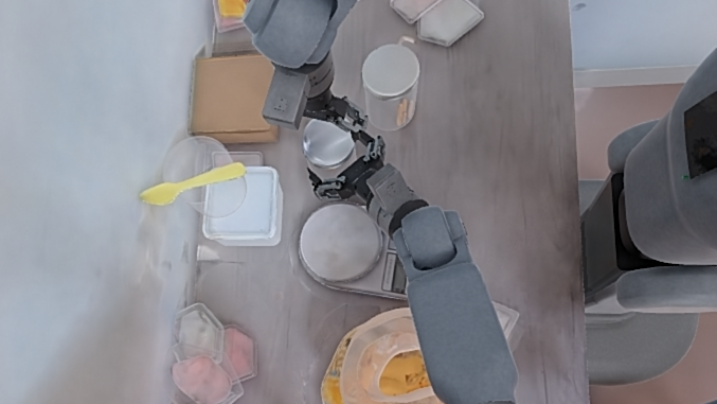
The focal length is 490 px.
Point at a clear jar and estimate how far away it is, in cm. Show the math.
Pixel: (396, 109)
Edges: (366, 111), (415, 104)
Size in the image = sqrt((415 - 366)**2 + (111 - 104)**2) = 49 px
Physical size ~ 8.6 cm
Distance = focal length * physical size / size in the image = 490 * 8.6 / 49 = 86.0 cm
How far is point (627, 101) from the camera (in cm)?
158.3
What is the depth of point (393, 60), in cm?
78.7
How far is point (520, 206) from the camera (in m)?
0.851
